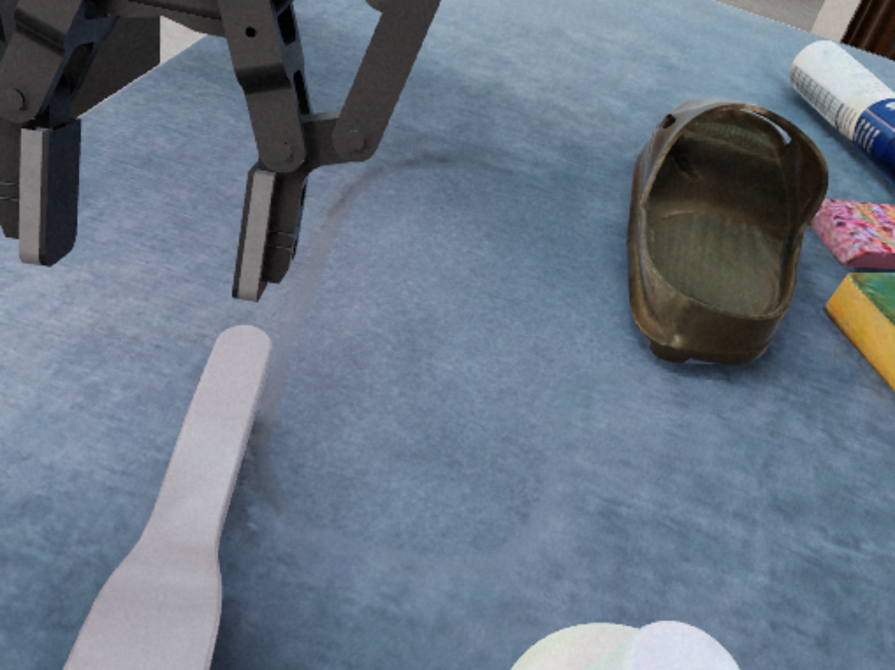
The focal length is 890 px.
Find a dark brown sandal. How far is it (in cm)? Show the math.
Position in the image: (702, 162)
Endpoints: (629, 207), (799, 260)
Size in the image = √((799 - 629)² + (260 - 207)²) = 178 px
Actual size ≈ 11.0 cm
Distance = focal length × actual size / size in the image = 890 × 11.0 / 178 = 55.0 cm
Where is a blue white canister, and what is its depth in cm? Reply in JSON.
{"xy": [883, 116], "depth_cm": 70.1}
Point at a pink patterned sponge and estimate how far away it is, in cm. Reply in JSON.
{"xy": [860, 224], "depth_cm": 61.2}
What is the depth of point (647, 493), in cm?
38.9
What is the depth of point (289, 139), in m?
0.228
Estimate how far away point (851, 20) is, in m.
1.409
